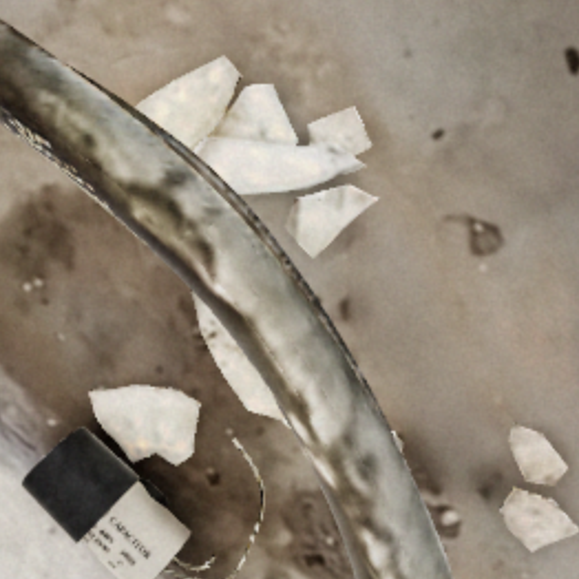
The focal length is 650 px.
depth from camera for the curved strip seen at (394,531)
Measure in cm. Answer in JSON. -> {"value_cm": 7.2}
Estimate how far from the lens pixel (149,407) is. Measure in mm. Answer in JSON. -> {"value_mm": 258}
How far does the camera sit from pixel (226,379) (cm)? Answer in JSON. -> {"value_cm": 24.7}
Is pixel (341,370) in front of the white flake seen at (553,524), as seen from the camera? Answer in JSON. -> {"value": true}
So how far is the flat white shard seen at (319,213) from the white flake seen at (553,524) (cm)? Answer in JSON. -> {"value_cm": 13.5}
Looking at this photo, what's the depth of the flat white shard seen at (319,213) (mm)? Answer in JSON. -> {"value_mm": 221}
